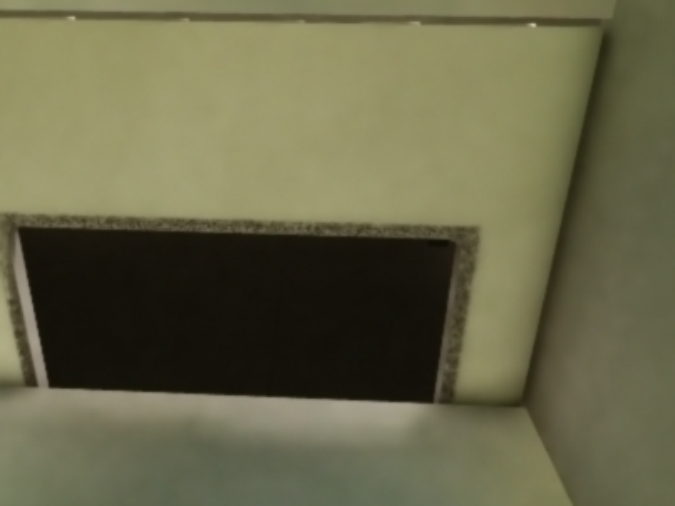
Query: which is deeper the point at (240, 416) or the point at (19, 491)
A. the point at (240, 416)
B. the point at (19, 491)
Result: A
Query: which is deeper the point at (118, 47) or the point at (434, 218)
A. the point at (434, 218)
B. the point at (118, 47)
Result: A
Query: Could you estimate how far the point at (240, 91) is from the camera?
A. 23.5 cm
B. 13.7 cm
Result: A
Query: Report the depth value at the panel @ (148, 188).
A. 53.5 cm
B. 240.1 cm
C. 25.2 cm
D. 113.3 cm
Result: C
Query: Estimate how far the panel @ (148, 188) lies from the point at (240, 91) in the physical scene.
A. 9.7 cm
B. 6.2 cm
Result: B
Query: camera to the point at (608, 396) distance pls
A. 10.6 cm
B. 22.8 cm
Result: B
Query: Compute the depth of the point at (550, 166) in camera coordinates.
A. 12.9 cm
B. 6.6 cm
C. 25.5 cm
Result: C
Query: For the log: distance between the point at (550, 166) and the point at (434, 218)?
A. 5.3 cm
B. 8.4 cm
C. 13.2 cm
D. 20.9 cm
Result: A
